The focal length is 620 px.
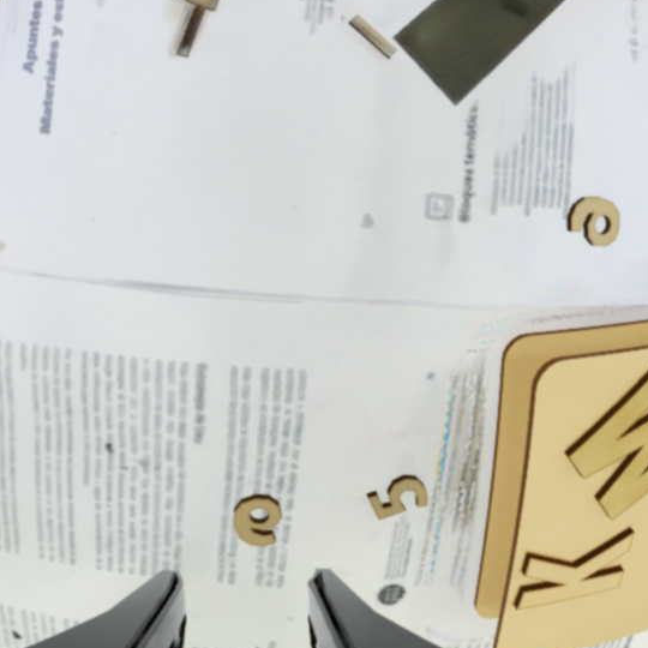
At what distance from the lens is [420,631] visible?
7.50 inches

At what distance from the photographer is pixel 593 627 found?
0.17 m

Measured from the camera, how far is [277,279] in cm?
15.6

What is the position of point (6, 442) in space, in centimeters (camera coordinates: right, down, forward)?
(-8.9, 3.8, 16.1)

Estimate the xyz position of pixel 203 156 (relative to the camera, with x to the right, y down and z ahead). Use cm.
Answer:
(-3.0, -4.1, 14.7)

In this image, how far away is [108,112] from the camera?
0.14m

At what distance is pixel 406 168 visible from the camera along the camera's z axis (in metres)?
0.15

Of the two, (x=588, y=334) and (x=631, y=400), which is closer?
(x=631, y=400)

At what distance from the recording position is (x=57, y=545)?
0.559ft

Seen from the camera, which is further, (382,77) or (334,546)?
(334,546)

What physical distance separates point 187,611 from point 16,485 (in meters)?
0.07

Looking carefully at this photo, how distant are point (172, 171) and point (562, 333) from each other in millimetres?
114

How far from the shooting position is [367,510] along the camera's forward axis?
176 mm

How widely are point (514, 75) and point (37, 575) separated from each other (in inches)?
8.04

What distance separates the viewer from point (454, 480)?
176 millimetres

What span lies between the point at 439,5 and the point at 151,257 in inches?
3.91
